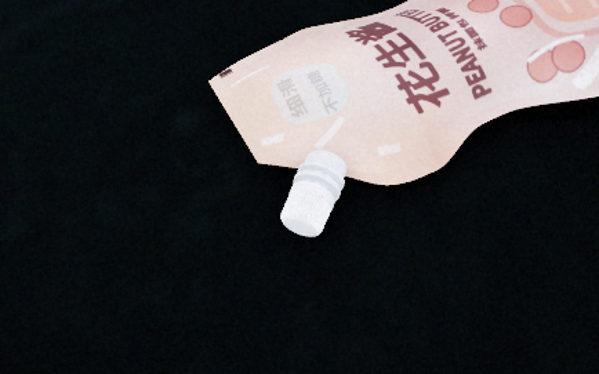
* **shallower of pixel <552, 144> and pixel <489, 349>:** Pixel <489, 349>
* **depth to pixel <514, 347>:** 11.9 cm
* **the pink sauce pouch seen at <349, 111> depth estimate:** 15.1 cm
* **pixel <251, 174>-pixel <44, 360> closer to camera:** Pixel <44, 360>
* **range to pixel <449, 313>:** 12.5 cm
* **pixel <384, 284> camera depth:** 13.0 cm
